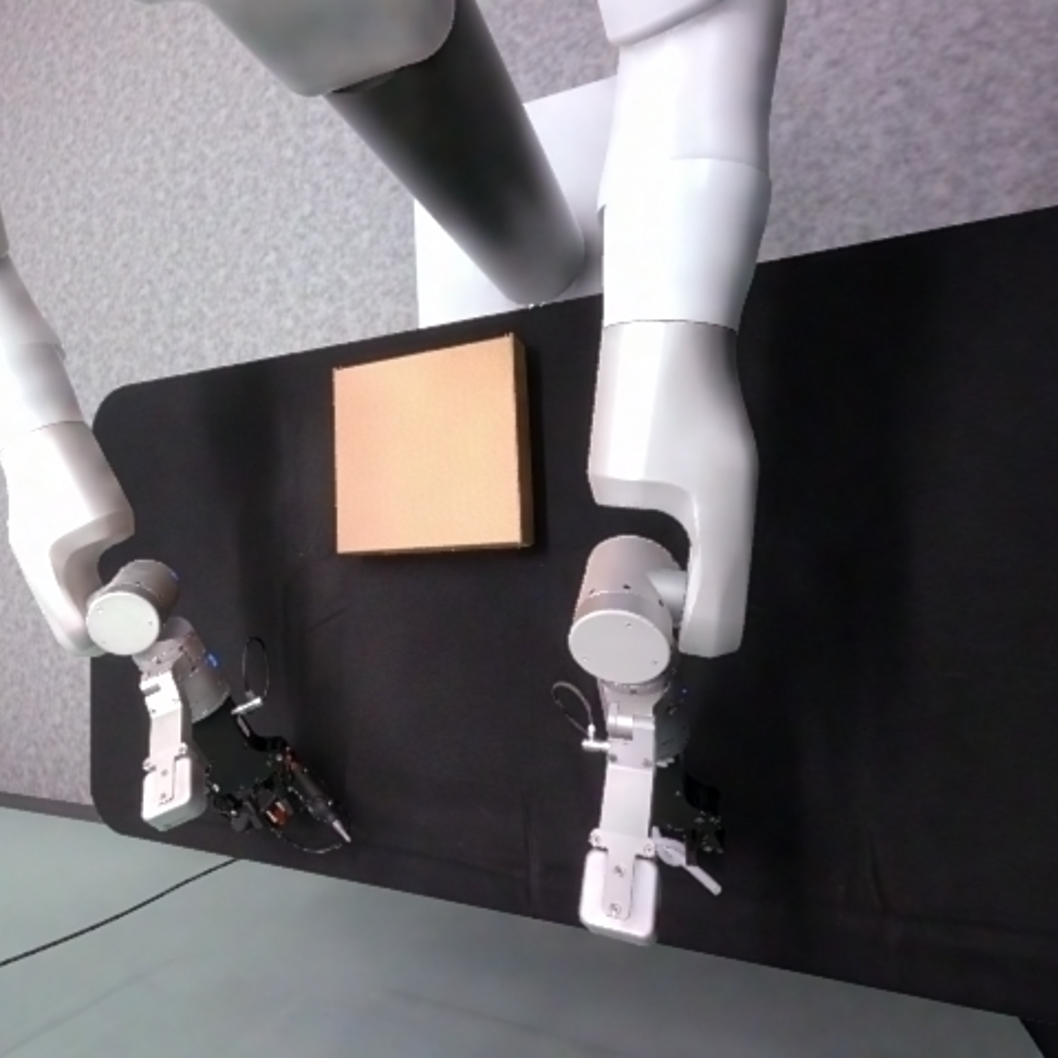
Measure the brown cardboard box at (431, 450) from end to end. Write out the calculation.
True size ≈ 19.9 cm
Opposite edges: (427, 352), (436, 550)
Size in pixels = sqrt((436 - 427)^2 + (550 - 352)^2) = 198 px
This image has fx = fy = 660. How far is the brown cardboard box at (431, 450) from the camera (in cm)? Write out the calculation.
Depth = focal length * true size / size in pixels = 660 * 19.9 / 198 = 66.3 cm
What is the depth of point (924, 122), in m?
1.158
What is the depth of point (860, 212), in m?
1.192
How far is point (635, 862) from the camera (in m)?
0.387
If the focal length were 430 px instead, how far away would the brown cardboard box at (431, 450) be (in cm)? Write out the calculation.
Depth = focal length * true size / size in pixels = 430 * 19.9 / 198 = 43.2 cm
